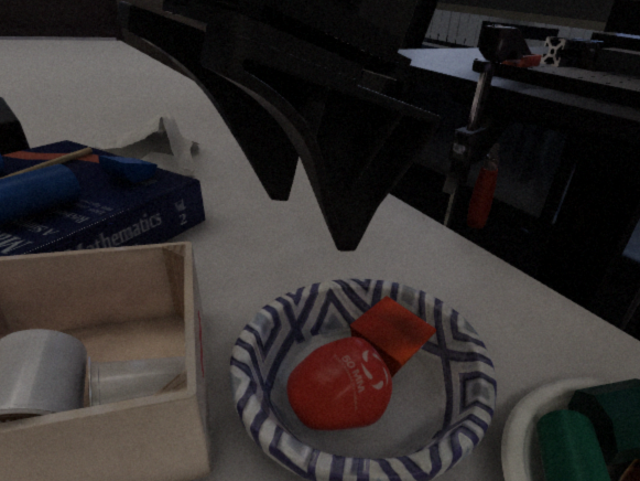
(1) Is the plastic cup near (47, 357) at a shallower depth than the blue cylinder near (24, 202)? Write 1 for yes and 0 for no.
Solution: 1
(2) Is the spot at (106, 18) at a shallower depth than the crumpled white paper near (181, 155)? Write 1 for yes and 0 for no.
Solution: 0
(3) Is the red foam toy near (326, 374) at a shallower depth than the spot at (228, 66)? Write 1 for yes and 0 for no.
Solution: 0
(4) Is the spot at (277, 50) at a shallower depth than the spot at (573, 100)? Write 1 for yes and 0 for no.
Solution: 1
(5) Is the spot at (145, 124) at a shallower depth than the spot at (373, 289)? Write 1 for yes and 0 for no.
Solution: 0
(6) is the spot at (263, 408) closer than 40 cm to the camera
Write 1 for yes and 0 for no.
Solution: 1
